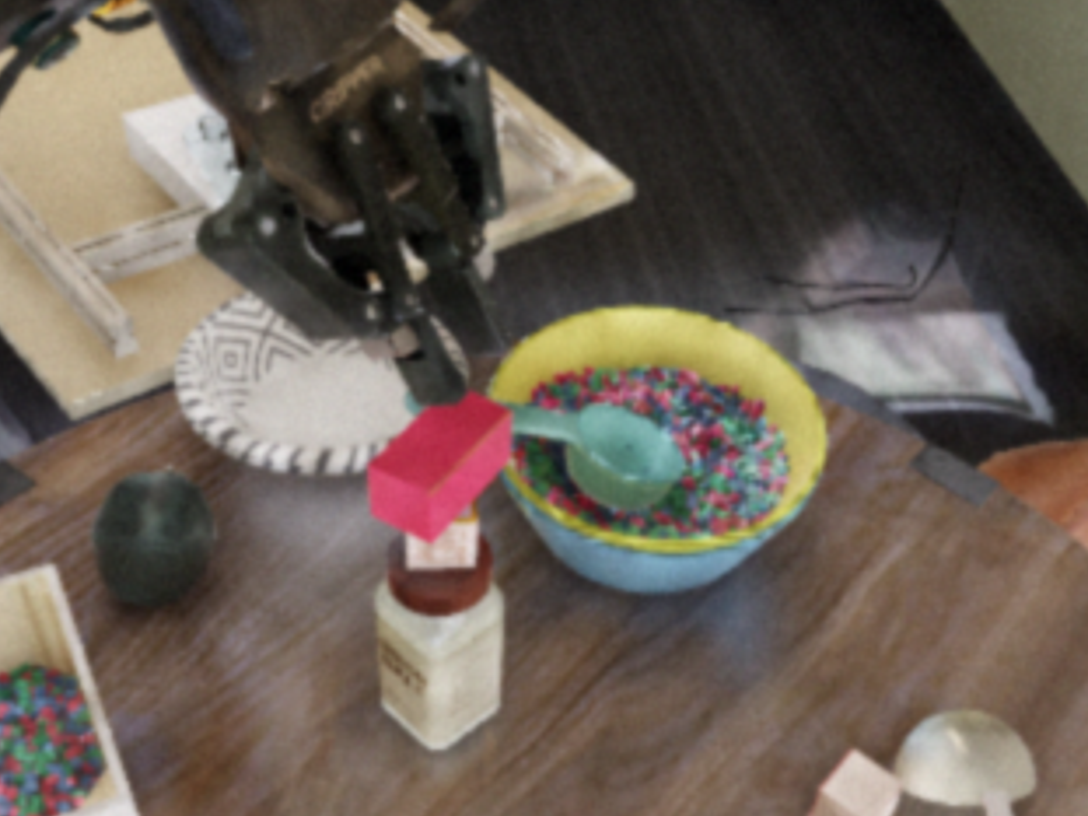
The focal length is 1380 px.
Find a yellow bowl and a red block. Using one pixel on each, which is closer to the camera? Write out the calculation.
Yellow bowl: at (659, 344), depth ≈ 77.2 cm
Red block: at (428, 502), depth ≈ 52.9 cm
Comparison: 52.9 < 77.2
Closer: red block
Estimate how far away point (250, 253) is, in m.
0.425
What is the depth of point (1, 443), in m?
2.061
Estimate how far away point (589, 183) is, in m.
1.462
